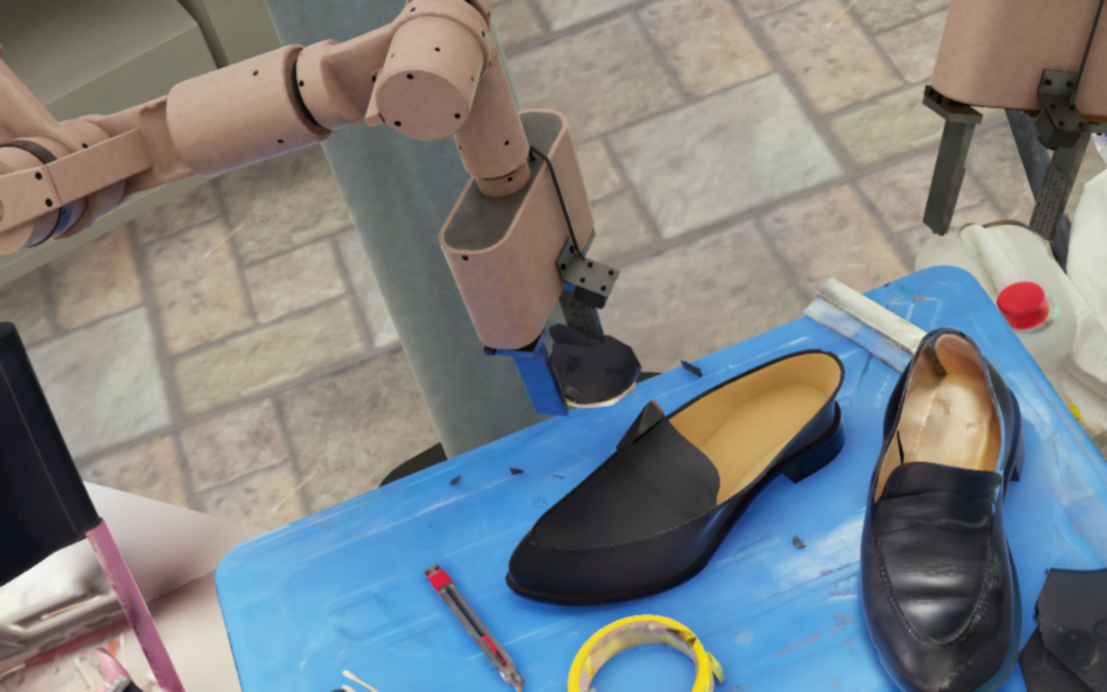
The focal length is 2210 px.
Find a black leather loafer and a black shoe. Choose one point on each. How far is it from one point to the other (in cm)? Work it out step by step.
Black leather loafer: at (925, 597), depth ≈ 146.6 cm
Black shoe: at (695, 475), depth ≈ 157.8 cm
Offset in the image plane ≈ 16.4 cm
Depth offset = 157.8 - 146.6 = 11.2 cm
Distance = √(offset in the image plane² + depth offset²) = √(16.4² + 11.2²) = 19.9 cm
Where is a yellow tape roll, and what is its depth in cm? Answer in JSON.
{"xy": [625, 630], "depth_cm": 154.8}
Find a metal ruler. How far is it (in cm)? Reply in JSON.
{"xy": [880, 333], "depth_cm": 172.2}
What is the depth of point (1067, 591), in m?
1.49
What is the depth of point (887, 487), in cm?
152.8
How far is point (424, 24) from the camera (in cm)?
138.1
